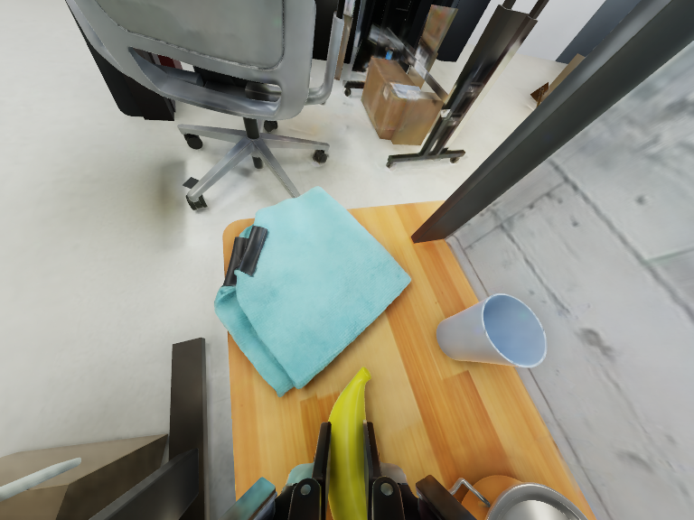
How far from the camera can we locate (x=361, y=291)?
7.68 inches

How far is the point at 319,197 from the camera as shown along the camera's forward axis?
0.774 ft

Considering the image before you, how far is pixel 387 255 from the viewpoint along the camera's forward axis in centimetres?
21.6

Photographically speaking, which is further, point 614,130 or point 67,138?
point 67,138

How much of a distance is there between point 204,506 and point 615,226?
0.829 m

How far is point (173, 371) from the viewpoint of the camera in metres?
0.567

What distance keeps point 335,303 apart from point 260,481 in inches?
4.44

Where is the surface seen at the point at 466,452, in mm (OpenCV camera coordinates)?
(93, 150, 164)

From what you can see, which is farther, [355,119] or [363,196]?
[355,119]

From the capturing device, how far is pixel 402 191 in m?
1.129

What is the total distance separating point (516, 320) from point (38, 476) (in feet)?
1.128

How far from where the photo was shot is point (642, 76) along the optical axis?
0.365 feet

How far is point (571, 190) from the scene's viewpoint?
0.486ft

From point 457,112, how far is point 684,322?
1.221 m

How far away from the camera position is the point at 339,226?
223 mm

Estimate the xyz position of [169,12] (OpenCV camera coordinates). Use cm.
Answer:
(-32.5, -45.4, 38.6)
